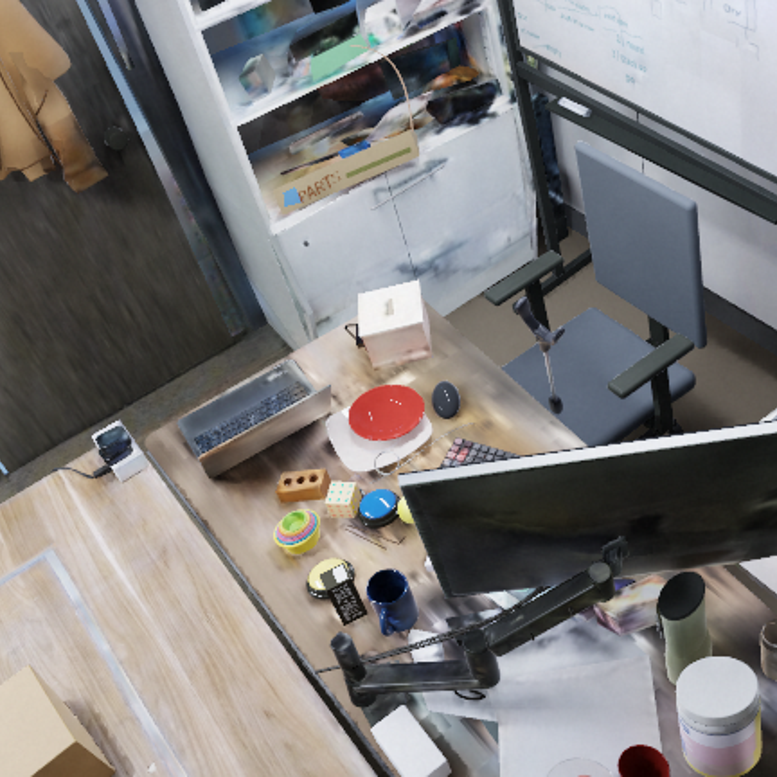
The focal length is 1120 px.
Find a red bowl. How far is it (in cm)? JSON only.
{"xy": [376, 423], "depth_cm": 248.7}
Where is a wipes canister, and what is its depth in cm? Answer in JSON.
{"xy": [732, 698], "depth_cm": 166.1}
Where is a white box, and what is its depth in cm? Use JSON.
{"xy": [385, 326], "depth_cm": 254.4}
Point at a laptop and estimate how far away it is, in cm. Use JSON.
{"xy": [232, 428], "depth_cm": 256.1}
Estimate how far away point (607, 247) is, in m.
2.966
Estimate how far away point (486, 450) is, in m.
2.350
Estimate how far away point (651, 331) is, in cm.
308.8
